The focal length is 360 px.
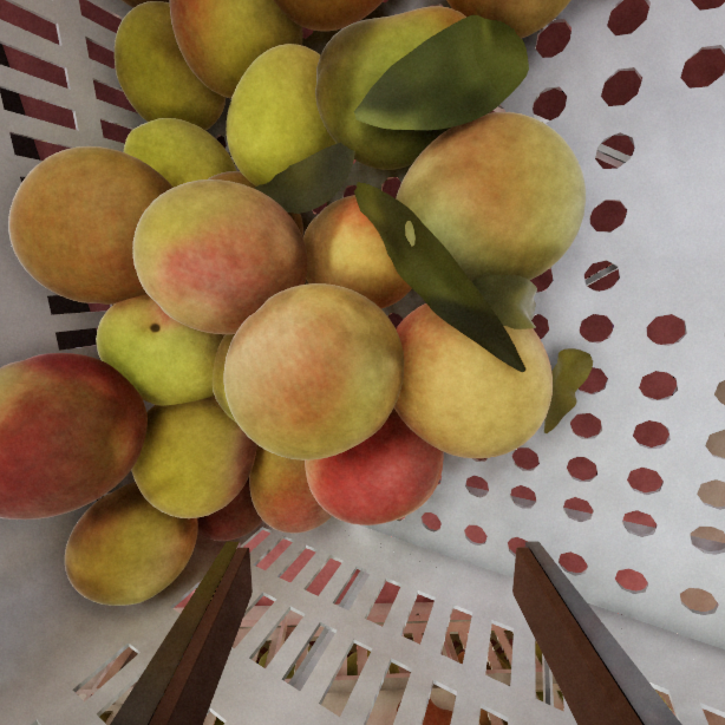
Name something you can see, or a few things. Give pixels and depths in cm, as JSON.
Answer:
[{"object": "reddish fruit", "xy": [89, 435], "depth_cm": 12.5}, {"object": "yellow-green peach", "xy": [187, 436], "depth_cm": 15.0}]

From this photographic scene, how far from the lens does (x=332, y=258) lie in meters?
0.126

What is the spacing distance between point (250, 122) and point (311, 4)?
4.5 cm

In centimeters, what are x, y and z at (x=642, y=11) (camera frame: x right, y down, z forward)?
(16.1, -20.1, 20.4)

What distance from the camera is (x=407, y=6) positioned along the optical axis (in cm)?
14.5

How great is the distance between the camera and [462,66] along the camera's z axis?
3.95 inches

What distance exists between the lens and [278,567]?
18.4 cm

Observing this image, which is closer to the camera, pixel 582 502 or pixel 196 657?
pixel 196 657

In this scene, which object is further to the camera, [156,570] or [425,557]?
[425,557]

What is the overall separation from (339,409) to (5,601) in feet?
0.583

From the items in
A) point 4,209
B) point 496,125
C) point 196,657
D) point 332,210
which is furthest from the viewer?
point 4,209

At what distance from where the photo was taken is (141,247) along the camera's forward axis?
11.4cm

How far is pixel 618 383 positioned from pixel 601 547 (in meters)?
0.071

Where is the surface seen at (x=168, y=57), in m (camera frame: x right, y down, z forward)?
(-0.086, -0.135, 0.159)

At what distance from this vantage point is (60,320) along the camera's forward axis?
0.551 feet

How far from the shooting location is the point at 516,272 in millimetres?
108

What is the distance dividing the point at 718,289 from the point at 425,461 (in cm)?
11.4

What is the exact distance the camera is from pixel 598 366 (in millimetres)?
138
